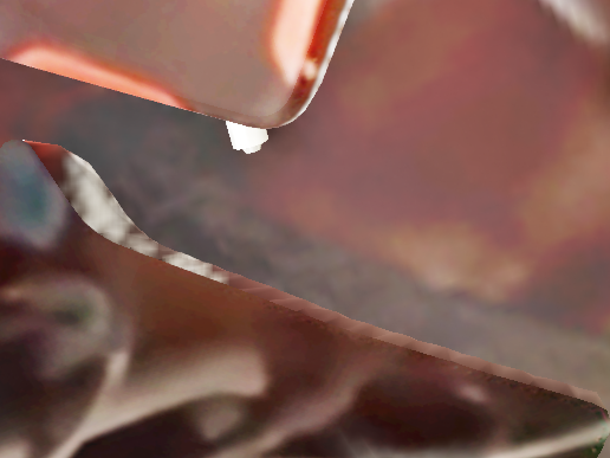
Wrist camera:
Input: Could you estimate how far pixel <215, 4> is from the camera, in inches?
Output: approx. 8.5 in
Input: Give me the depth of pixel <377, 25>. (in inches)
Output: approx. 10.3 in
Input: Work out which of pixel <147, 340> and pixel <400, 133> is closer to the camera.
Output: pixel <147, 340>
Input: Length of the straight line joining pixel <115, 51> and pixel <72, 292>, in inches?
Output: approx. 2.0 in
